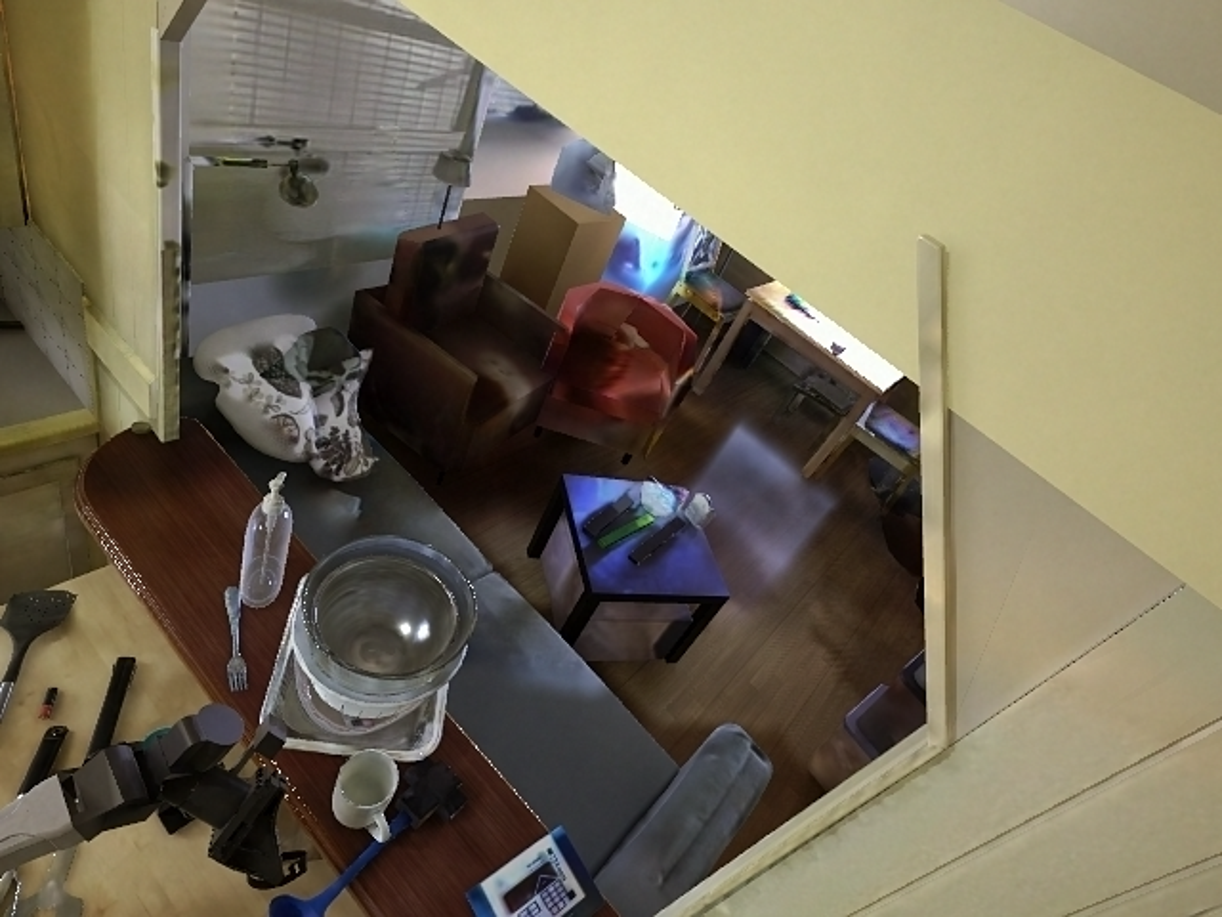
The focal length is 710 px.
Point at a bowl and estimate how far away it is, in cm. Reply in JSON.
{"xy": [375, 606], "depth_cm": 117.9}
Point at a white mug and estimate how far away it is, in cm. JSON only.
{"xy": [371, 776], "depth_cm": 108.1}
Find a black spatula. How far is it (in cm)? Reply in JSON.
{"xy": [20, 621], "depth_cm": 119.4}
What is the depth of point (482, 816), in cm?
112.5
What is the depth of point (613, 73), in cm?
55.8
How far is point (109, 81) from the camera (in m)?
1.058
